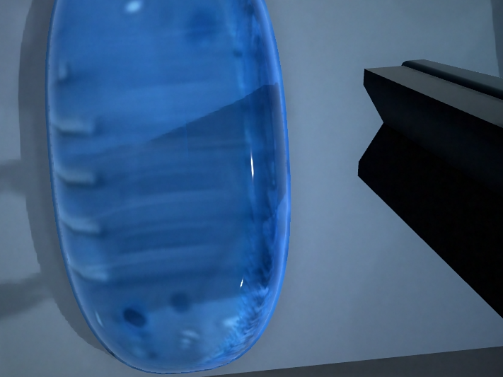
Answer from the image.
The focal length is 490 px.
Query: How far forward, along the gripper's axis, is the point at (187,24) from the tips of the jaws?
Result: about 7 mm
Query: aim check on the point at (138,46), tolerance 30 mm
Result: yes
